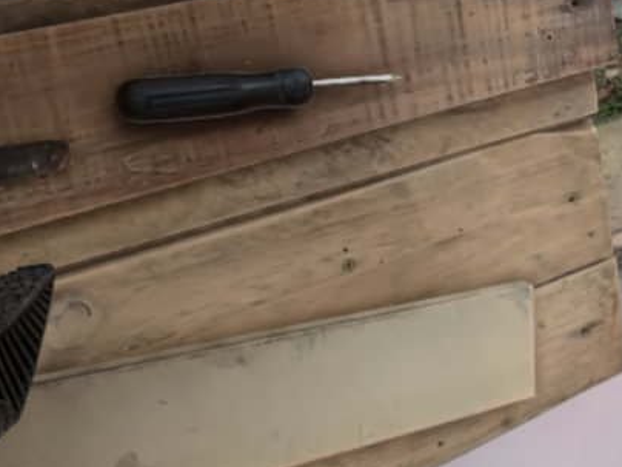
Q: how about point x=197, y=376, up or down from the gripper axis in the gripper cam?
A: down
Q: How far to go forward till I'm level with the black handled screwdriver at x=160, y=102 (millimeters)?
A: 55
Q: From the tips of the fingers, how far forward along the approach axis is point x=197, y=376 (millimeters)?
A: 76
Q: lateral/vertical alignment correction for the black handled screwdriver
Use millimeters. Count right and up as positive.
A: [24, 9]
